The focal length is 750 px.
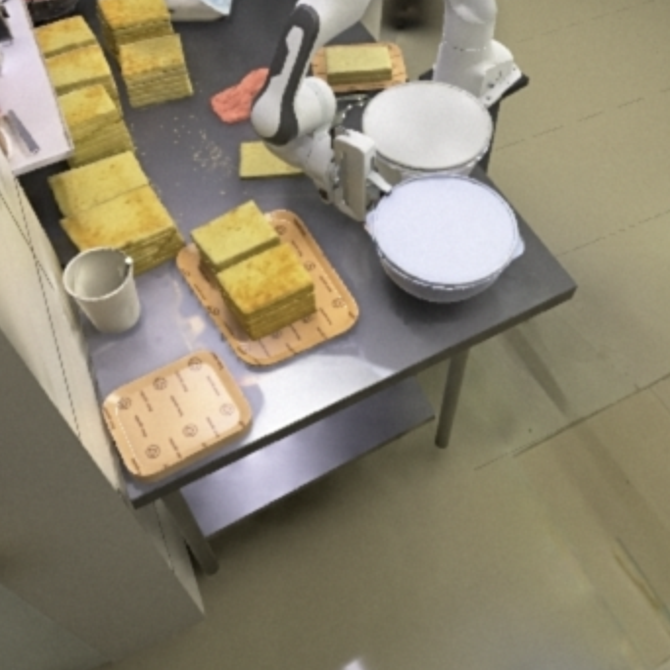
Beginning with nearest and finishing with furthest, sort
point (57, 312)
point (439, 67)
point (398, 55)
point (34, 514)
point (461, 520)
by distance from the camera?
point (34, 514) → point (57, 312) → point (439, 67) → point (398, 55) → point (461, 520)

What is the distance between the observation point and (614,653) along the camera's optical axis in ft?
6.07

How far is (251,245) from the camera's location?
4.509ft

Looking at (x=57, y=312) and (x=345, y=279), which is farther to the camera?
(x=345, y=279)

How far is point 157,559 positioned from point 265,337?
46.8cm

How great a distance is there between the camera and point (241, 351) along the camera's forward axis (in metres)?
1.35

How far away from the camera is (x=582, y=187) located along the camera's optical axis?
8.739 ft

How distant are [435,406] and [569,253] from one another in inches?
29.72

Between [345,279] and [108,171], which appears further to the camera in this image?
[108,171]

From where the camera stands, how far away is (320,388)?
1.32m

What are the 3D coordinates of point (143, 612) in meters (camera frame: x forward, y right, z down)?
(1.649, -0.401, 0.581)

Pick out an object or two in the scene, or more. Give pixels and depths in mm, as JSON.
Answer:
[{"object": "light brown cake board", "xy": [143, 430], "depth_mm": 1258}, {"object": "round white container", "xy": [457, 138], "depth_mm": 1474}, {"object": "white cup", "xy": [100, 277], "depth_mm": 1383}]

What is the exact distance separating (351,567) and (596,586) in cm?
62.6

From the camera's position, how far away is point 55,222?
5.045 ft

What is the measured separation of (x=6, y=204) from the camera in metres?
1.10

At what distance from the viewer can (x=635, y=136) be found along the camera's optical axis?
9.185 feet

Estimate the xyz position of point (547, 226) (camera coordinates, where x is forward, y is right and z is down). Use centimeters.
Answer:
(256.9, 74.6, -38.1)

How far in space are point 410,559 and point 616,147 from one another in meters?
1.77
